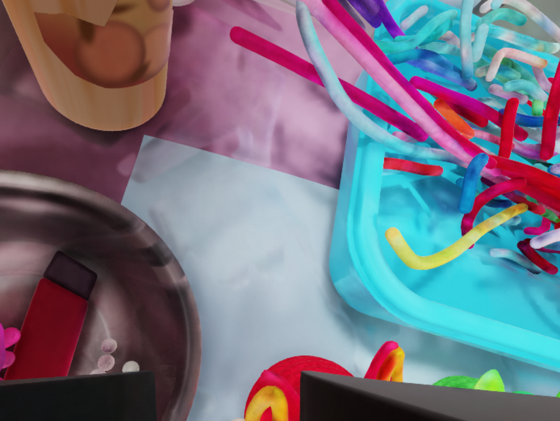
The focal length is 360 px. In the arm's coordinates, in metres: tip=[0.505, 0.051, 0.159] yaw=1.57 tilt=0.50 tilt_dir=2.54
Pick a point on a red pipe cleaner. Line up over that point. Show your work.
Red pipe cleaner: pixel (420, 170)
Going straight down, the gripper lands at: (193, 384)
Gap right in the image ~ 0.159 m
Gap up in the image ~ 0.149 m
Image right, in the arm's axes = (cos(yaw), sin(yaw)) = (cos(1.57), sin(1.57)) = (0.001, 1.000)
Image up, in the arm's axes = (-sin(yaw), cos(yaw)) = (-1.000, 0.001)
Move = gap right * image right + gap up * image up = 0.159 * (0.001, 1.000) + 0.149 * (-1.000, 0.001) = (-0.149, 0.159) m
New position = tip + move = (0.505, 0.051) + (-0.149, 0.159) = (0.356, 0.210) m
Distance to move = sqrt((-0.149)**2 + 0.159**2) = 0.218 m
Lined up before moving (within 0.02 m)? 0.218 >= 0.02, so no
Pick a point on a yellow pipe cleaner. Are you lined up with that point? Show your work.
Yellow pipe cleaner: pixel (410, 260)
Going straight down, the gripper lands at: (193, 384)
Gap right in the image ~ 0.095 m
Gap up in the image ~ 0.056 m
Image right, in the arm's axes = (cos(yaw), sin(yaw)) = (cos(1.57), sin(1.57)) = (0.001, 1.000)
Image up, in the arm's axes = (-sin(yaw), cos(yaw)) = (-1.000, 0.001)
Move = gap right * image right + gap up * image up = 0.095 * (0.001, 1.000) + 0.056 * (-1.000, 0.001) = (-0.056, 0.095) m
New position = tip + move = (0.505, 0.051) + (-0.056, 0.095) = (0.449, 0.146) m
Distance to move = sqrt((-0.056)**2 + 0.095**2) = 0.110 m
Lined up (within 0.02 m)? 0.110 >= 0.02, so no
